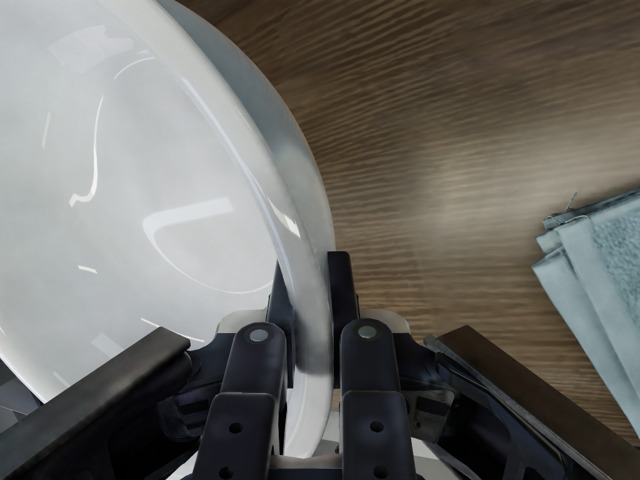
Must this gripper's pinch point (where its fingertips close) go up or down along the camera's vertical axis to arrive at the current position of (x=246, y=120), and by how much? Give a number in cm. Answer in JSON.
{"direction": "up", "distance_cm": 3.8}

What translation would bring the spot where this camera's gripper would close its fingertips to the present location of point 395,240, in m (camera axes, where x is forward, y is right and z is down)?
(0.155, 0.047, -0.012)

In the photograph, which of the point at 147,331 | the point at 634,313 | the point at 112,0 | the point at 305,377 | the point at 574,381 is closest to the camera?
the point at 112,0

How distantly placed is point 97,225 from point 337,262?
0.162 meters

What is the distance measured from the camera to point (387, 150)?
11.90 inches

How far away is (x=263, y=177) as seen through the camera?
12.1 centimetres

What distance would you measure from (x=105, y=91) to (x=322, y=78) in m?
0.122

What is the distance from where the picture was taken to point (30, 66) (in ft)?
0.724

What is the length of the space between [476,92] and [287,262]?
0.175 m

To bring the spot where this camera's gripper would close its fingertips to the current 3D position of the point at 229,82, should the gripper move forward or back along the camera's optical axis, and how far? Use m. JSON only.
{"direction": "back", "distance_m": 0.029}

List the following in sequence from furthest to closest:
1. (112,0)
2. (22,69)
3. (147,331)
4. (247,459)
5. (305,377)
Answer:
1. (147,331)
2. (22,69)
3. (305,377)
4. (112,0)
5. (247,459)

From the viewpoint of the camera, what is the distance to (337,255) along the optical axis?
15.9 cm

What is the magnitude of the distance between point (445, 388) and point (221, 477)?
2.04 inches

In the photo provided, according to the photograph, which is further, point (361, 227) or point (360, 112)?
point (361, 227)

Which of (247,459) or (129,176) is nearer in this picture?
(247,459)

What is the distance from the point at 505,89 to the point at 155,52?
0.604 ft

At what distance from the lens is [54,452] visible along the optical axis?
9.8 centimetres

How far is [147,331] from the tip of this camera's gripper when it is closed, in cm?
13.3

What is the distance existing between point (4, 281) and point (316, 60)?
7.65 inches

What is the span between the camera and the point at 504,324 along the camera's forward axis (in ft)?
1.003

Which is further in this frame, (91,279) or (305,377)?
(91,279)

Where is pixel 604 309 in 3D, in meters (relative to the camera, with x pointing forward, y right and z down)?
(0.249, 0.130, 0.032)

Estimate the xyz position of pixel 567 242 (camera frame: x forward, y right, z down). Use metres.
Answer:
(0.247, 0.112, 0.001)

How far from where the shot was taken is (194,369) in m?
0.120

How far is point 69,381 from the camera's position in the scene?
250mm

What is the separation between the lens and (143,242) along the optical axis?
0.882 feet

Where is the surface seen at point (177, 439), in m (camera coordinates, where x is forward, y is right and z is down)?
(0.124, -0.033, 0.045)
